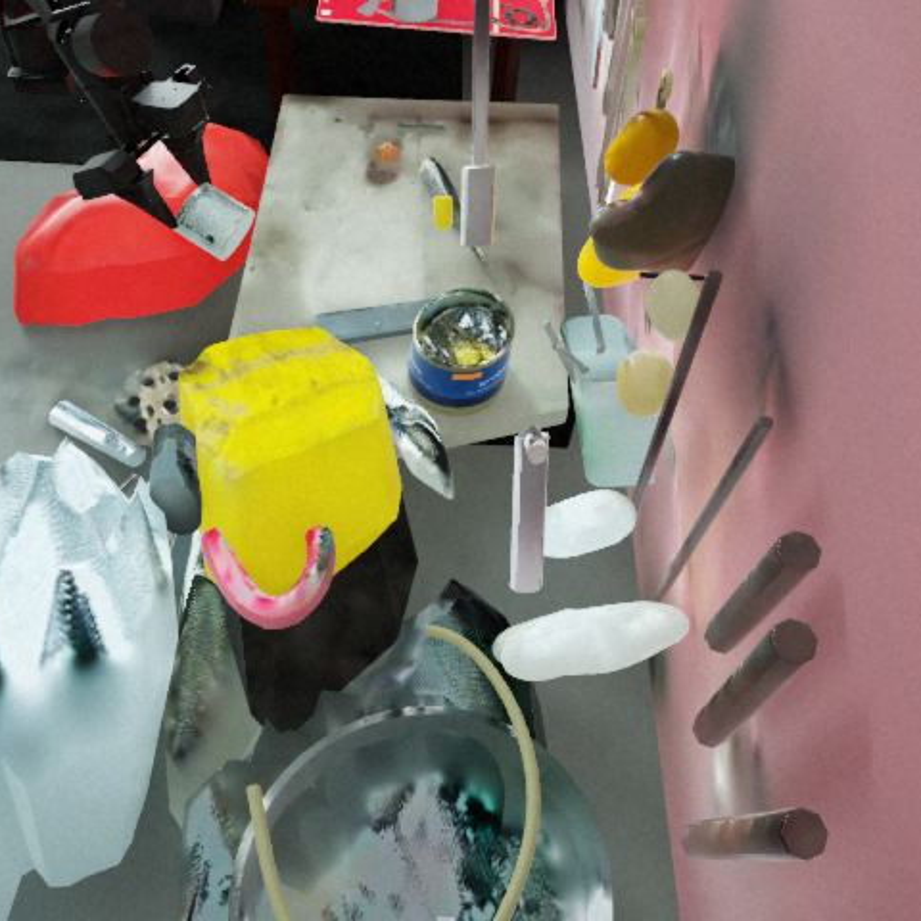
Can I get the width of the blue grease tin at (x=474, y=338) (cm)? Around 9.4 centimeters
